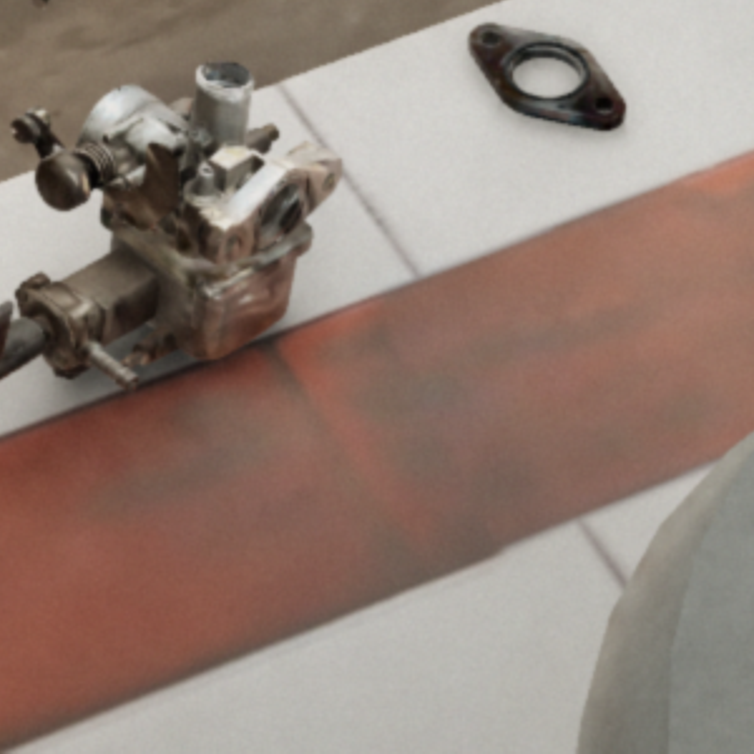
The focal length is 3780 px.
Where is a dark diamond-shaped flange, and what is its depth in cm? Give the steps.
Pixel: (506, 36)
Edges: (475, 62), (617, 91)
Apparent span = sqrt((617 - 475)**2 + (91 - 62)**2) = 145 px
Actual span ~ 5.0 cm
Distance from the camera = focal length * actual span / apparent span = 3780 * 5.0 / 145 = 130.3 cm
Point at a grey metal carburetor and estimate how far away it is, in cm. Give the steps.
Pixel: (234, 219)
Edges: (94, 108), (159, 359)
Apparent span = sqrt((159 - 94)**2 + (359 - 108)**2) = 259 px
Actual span ~ 8.3 cm
Distance from the camera = focal length * actual span / apparent span = 3780 * 8.3 / 259 = 121.1 cm
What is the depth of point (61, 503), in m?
1.181
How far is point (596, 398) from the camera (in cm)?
120.0
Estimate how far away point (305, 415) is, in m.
1.201
